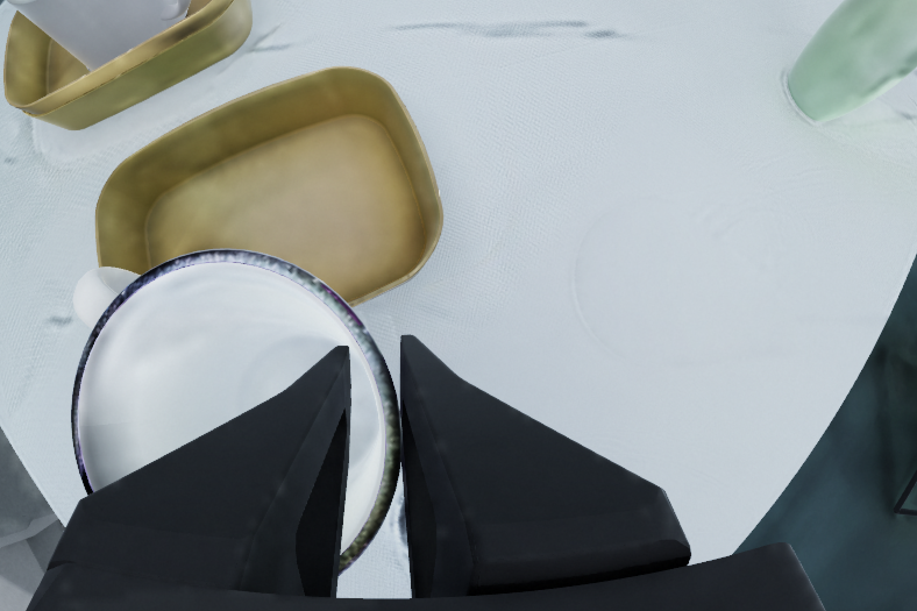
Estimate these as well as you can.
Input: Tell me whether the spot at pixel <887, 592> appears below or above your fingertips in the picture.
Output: Below.
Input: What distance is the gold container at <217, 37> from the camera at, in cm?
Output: Around 26.3 cm.
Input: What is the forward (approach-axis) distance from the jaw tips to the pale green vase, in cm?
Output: Around 10.0 cm.
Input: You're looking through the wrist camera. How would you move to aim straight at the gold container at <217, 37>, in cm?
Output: 9.5 cm to the left and 7.3 cm up.
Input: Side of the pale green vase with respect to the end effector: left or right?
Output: Right.
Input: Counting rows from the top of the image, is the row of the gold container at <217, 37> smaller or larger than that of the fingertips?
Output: Smaller.
